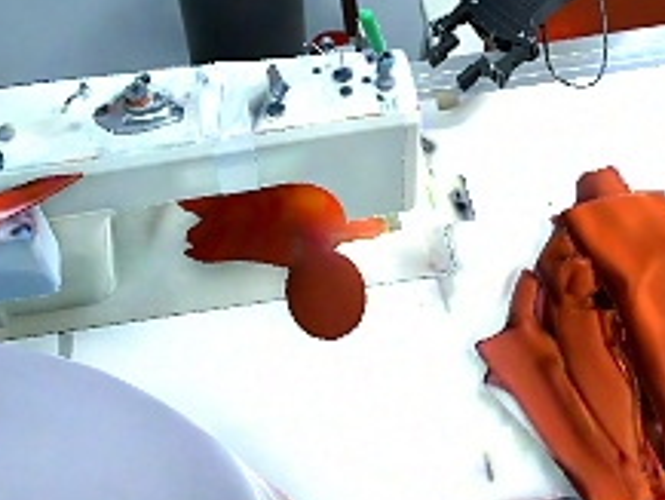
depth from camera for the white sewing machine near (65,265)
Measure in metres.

1.001

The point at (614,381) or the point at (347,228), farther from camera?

point at (347,228)

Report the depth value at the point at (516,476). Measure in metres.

0.965

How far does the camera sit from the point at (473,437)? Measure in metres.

0.985

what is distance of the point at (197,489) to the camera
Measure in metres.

0.733

